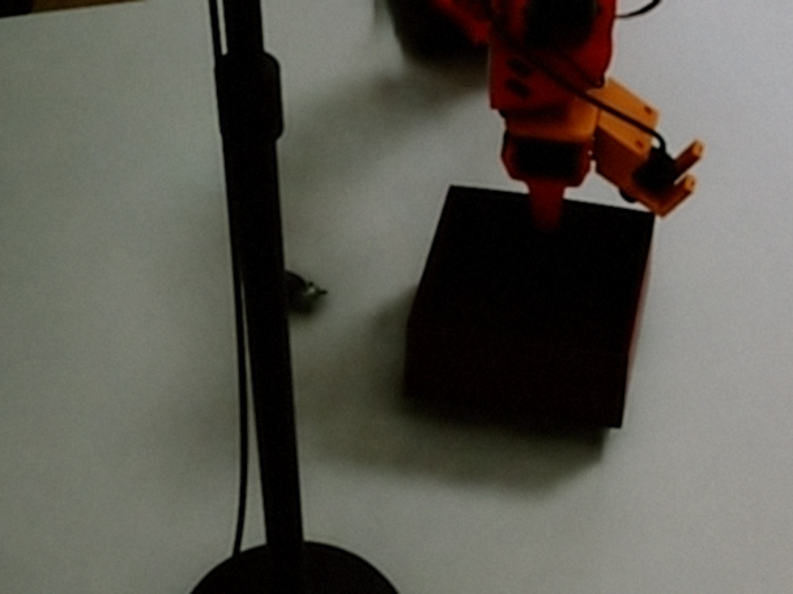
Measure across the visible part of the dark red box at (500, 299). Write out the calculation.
Physical size ≈ 12.3 cm
Opposite edges: (418, 287), (641, 320)
Apparent size = √((641 − 418)² + (320 − 287)²) = 225 px
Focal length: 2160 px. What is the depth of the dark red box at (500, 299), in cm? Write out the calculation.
Depth = focal length × physical size / apparent size = 2160 × 12.3 / 225 = 118.1 cm
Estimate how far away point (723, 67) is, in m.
1.397
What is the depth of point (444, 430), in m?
1.181
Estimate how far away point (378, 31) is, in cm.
140.3
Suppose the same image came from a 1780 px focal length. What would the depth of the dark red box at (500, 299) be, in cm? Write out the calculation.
Depth = focal length × physical size / apparent size = 1780 × 12.3 / 225 = 97.3 cm
